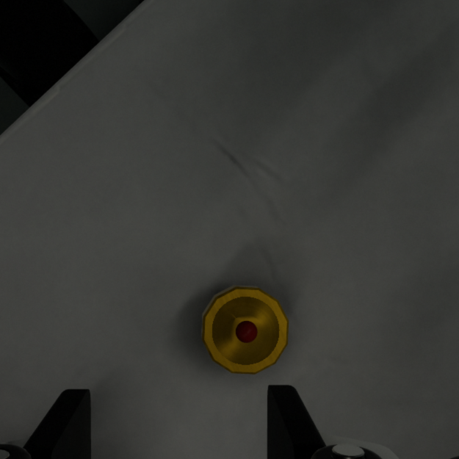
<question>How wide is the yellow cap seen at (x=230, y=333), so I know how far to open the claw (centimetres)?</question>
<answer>3.1 cm.</answer>
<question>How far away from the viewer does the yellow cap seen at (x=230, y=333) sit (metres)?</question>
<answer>0.207 m.</answer>
